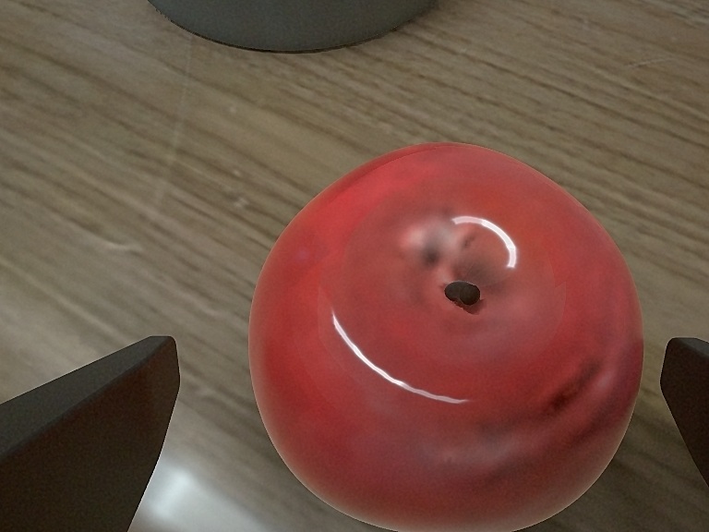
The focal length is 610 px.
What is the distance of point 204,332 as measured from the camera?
0.165m

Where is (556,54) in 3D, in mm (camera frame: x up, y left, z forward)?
(69, -66, 201)

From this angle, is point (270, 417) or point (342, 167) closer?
point (270, 417)

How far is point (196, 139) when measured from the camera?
7.50 inches

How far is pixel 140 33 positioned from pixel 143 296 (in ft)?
0.317

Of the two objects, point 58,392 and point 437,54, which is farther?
point 437,54

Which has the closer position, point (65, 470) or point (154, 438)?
point (65, 470)

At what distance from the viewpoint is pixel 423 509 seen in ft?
0.303

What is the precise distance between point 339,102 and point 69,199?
0.285 ft

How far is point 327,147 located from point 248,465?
0.095 metres

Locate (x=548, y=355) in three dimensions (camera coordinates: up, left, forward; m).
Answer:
(-0.013, -0.027, 0.087)

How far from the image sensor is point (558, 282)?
91mm

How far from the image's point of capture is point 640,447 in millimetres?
150

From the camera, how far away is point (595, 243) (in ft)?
0.315

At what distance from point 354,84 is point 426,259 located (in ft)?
0.384

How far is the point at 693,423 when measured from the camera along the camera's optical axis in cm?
9.9

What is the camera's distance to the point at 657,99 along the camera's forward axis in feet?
0.634
